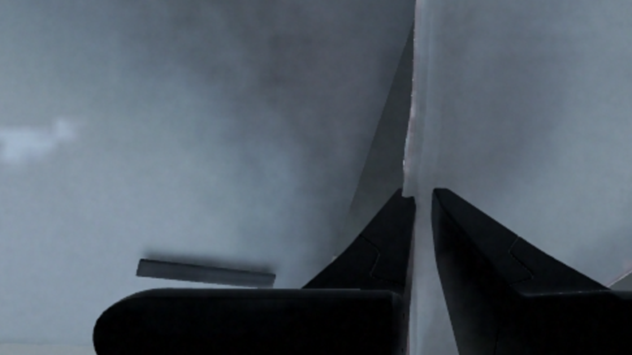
Of point 470,77 and point 566,198, the one in front from the camera's view is point 470,77.
Point 557,81 and point 566,198 sit about 5 cm from each other.
Point 421,178 sits 10 cm from the camera.
The range from the camera to point 423,303 is 12 cm.
